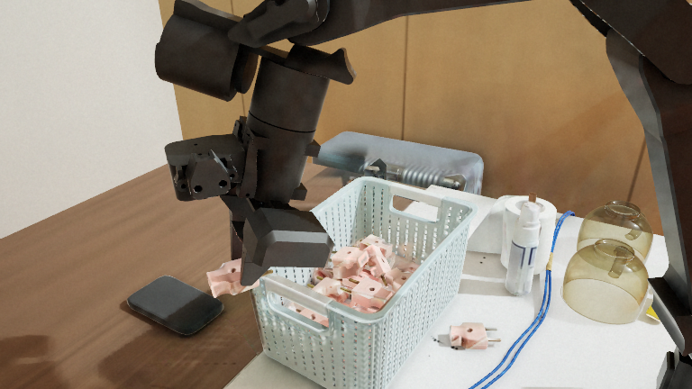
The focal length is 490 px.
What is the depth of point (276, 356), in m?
0.565
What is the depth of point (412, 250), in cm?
69.2
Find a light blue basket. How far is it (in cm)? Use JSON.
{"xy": [407, 320], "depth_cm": 51.9}
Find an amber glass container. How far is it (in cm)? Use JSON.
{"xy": [614, 293], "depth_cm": 59.8}
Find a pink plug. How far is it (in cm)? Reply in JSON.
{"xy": [227, 275], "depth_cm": 44.9}
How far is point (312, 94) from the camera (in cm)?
37.2
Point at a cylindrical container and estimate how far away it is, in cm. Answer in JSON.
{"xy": [528, 230], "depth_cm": 62.5}
